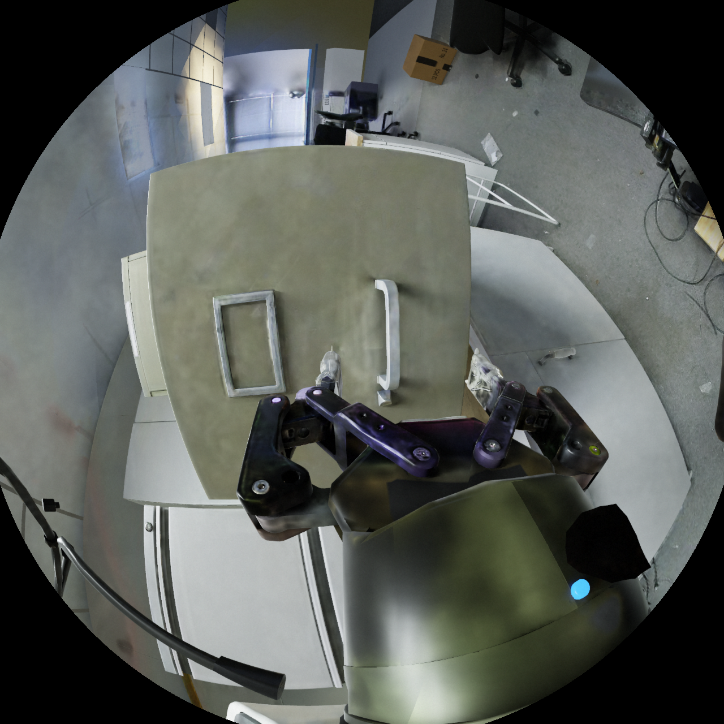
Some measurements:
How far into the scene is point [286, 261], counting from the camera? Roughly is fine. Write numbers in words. Twenty centimetres
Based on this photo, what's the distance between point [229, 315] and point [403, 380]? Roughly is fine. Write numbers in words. Seventeen centimetres
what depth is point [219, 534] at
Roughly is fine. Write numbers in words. Thirty-six centimetres
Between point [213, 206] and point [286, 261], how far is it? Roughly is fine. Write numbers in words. Eight centimetres
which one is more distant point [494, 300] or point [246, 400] Point [494, 300]
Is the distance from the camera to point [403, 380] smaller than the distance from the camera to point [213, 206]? No
